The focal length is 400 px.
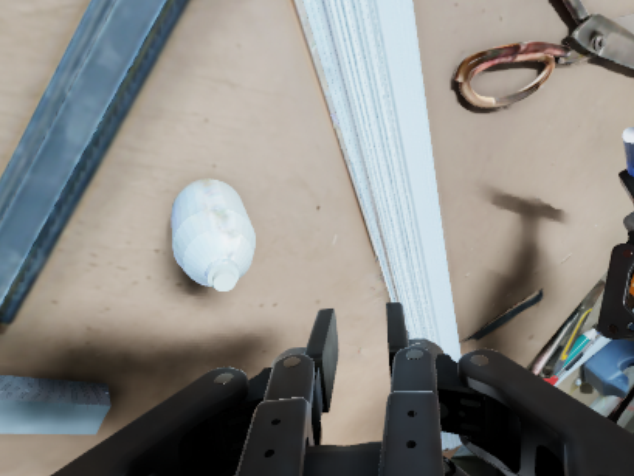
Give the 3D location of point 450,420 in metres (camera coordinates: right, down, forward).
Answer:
(0.039, 0.052, 0.108)

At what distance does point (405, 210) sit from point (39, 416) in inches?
9.52

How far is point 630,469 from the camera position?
0.065 metres

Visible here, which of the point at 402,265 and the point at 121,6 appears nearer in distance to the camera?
the point at 121,6

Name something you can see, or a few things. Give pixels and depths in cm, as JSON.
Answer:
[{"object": "scissors", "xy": [589, 42], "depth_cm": 24.3}, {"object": "small white glue bottle", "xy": [220, 256], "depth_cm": 17.9}]

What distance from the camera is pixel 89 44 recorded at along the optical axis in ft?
0.581

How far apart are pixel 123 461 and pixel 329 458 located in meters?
0.044

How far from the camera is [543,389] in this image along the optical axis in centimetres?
8.9

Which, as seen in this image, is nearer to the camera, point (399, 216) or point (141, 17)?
point (141, 17)

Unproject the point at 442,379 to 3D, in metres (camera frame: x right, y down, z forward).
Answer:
(0.037, 0.040, 0.109)

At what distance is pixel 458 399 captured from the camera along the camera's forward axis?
105 millimetres

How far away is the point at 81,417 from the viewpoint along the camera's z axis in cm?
25.8

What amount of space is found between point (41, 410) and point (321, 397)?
0.633ft

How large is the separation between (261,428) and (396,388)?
34 mm

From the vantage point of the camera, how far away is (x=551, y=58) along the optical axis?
0.789 ft

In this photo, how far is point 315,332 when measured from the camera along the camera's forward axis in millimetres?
143

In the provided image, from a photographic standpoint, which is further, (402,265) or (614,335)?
(402,265)

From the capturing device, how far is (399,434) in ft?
0.265
